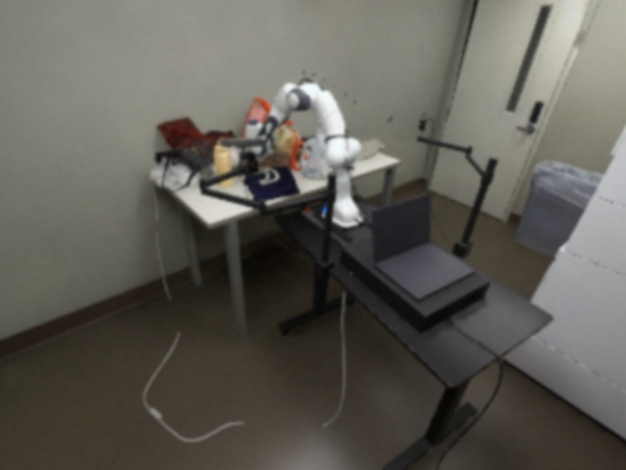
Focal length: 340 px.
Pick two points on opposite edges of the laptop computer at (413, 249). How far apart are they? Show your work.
Real span ≈ 37.3 cm
Edge pixels: (388, 205), (437, 292)
Apparent span = √((437 - 388)² + (292 - 205)²) = 100 px
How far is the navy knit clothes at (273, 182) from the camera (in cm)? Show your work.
Real span ≈ 26.1 cm
Edge pixels: (248, 188), (293, 179)
Apparent span = √((293 - 248)² + (188 - 179)²) = 46 px
Distance = focal length × real span / apparent span = 340 × 26.1 / 46 = 192.9 cm
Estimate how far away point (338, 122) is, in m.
1.600
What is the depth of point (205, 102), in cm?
218.0
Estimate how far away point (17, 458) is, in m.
1.631
